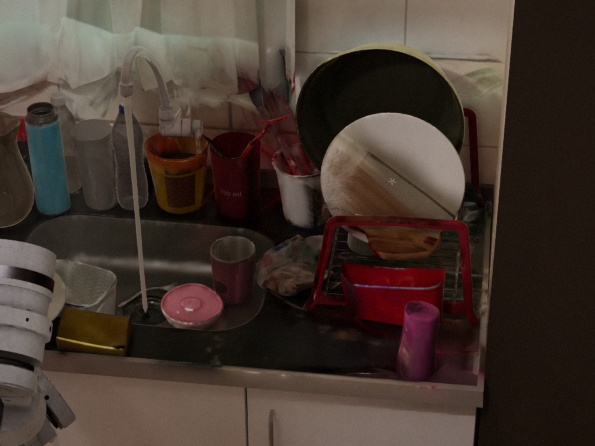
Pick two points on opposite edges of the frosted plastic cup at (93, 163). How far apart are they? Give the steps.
True span ≈ 17.3 cm
Opposite edges: (90, 119), (98, 210)
Apparent span = sqrt((98 - 90)^2 + (210 - 119)^2) = 91 px
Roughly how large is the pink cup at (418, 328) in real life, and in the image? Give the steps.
True span ≈ 13.5 cm
Opposite edges: (414, 380), (421, 301)
Apparent span = sqrt((421 - 414)^2 + (380 - 301)^2) = 79 px
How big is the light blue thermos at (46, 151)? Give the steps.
True span ≈ 21.6 cm
Opposite edges: (39, 102), (55, 214)
Apparent span = sqrt((55 - 39)^2 + (214 - 102)^2) = 113 px
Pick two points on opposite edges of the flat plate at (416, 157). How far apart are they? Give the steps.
True span ≈ 23.1 cm
Opposite edges: (323, 160), (463, 168)
Apparent span = sqrt((463 - 323)^2 + (168 - 160)^2) = 140 px
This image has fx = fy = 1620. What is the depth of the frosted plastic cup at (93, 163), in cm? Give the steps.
Depth = focal length * true span / apparent span = 1620 * 17.3 / 91 = 308.0 cm
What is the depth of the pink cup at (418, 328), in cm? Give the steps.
Depth = focal length * true span / apparent span = 1620 * 13.5 / 79 = 276.8 cm
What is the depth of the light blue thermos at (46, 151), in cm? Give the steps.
Depth = focal length * true span / apparent span = 1620 * 21.6 / 113 = 309.7 cm
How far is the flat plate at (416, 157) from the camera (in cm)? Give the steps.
Depth = focal length * true span / apparent span = 1620 * 23.1 / 140 = 267.3 cm
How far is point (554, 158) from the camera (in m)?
2.183
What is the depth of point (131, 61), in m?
2.728
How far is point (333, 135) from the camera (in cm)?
282.6
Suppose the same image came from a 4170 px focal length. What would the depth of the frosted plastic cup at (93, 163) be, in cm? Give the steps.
Depth = focal length * true span / apparent span = 4170 * 17.3 / 91 = 792.8 cm
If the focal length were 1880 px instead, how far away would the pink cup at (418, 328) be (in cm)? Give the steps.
Depth = focal length * true span / apparent span = 1880 * 13.5 / 79 = 321.3 cm
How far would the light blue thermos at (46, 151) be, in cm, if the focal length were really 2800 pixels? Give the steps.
Depth = focal length * true span / apparent span = 2800 * 21.6 / 113 = 535.2 cm
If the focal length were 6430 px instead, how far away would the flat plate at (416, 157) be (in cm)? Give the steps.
Depth = focal length * true span / apparent span = 6430 * 23.1 / 140 = 1061.0 cm
